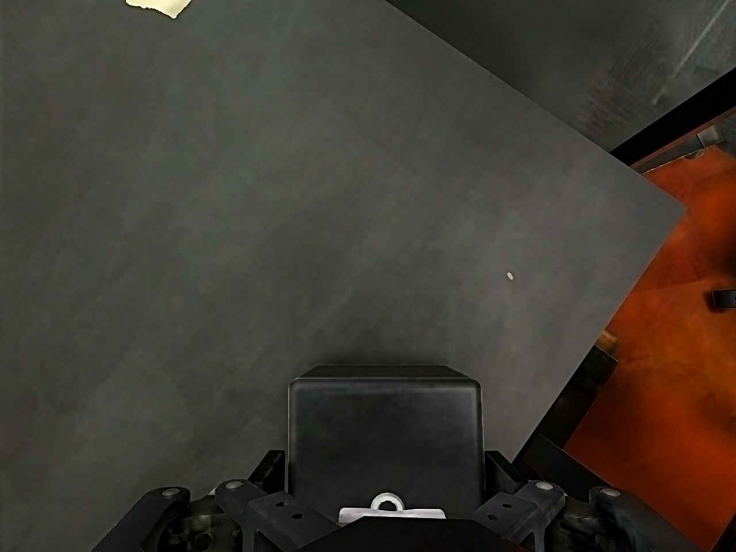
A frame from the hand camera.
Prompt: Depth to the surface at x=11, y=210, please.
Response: 23.6 centimetres.

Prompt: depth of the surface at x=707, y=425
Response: 93.7 centimetres.

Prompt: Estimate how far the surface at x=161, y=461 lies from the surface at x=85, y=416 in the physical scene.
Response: 5.1 centimetres.

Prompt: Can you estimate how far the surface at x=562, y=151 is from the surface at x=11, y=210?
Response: 33.2 centimetres.

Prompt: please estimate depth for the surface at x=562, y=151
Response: 23.5 centimetres.

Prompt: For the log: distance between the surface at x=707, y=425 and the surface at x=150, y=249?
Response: 122.9 centimetres.

